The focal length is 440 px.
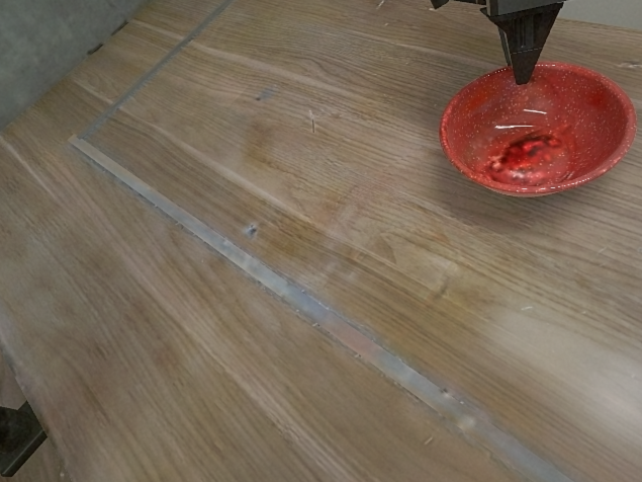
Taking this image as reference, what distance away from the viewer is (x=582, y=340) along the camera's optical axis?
1.148 ft

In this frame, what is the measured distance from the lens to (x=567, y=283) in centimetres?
37.5

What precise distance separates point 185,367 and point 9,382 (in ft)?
1.100

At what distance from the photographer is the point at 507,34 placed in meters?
0.391

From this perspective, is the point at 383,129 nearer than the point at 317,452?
No

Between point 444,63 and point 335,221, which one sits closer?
point 335,221

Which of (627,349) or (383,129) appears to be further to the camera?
(383,129)

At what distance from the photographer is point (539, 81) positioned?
44.3 cm

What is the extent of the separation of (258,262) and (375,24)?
15.79 inches

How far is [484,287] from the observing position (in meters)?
0.396

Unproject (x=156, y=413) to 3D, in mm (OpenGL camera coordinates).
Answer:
(-160, -167, -440)

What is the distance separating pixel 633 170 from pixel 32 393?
659mm

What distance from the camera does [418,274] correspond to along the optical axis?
0.422 meters

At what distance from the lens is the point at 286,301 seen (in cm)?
45.5

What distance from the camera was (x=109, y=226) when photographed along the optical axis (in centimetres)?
60.2

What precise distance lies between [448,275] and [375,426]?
147 millimetres

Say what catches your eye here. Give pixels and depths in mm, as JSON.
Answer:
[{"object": "red bowl", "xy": [545, 152], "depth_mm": 440}]

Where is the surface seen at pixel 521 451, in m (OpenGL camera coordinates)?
(0.146, -0.153, -0.328)
